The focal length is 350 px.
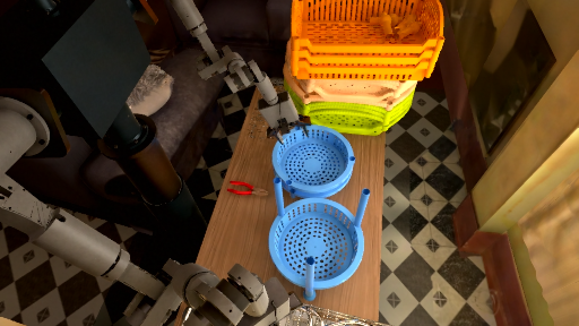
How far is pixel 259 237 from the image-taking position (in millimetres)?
1188

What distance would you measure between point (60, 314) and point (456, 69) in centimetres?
274.5

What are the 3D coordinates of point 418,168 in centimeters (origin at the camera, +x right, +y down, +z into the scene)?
(81.1, 3.2, 217.9)

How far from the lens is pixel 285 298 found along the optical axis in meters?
0.544

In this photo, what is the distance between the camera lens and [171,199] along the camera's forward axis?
118.7 cm

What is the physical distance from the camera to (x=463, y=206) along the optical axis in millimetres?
1843

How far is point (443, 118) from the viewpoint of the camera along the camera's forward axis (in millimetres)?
2406

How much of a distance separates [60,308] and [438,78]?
2.812m

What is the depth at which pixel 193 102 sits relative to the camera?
175.9 centimetres

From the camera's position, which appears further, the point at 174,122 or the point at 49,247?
the point at 174,122

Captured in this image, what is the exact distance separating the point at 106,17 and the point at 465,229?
1.797 meters

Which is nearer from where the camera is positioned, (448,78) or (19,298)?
(19,298)

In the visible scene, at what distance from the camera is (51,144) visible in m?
0.652

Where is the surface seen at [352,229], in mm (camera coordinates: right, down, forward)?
(200, 210, 1107)

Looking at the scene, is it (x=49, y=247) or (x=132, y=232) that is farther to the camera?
(x=132, y=232)

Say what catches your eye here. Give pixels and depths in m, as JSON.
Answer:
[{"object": "red handled pliers", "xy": [259, 190], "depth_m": 1.281}, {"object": "orange crate", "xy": [369, 59], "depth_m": 1.060}, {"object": "orange tube", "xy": [386, 19], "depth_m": 1.176}]

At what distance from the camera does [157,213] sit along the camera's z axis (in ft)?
3.979

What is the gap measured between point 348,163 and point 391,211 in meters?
0.927
